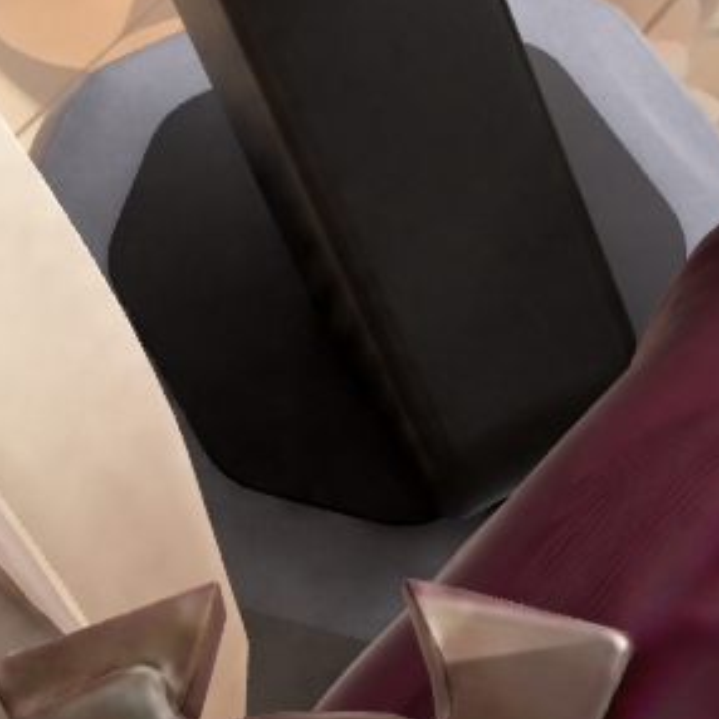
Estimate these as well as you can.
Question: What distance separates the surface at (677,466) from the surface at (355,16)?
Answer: About 46 centimetres, straight-line.

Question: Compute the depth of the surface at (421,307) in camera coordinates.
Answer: Looks like 61 centimetres.

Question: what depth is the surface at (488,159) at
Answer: 61 centimetres, roughly.

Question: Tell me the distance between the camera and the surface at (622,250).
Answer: Estimated at 74 centimetres.

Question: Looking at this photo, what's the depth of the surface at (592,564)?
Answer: Roughly 15 centimetres.

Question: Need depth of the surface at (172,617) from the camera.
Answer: Roughly 12 centimetres from the viewpoint.

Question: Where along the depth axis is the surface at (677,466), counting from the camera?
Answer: About 16 centimetres from the camera.

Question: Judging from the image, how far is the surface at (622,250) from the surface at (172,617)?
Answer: 65 centimetres

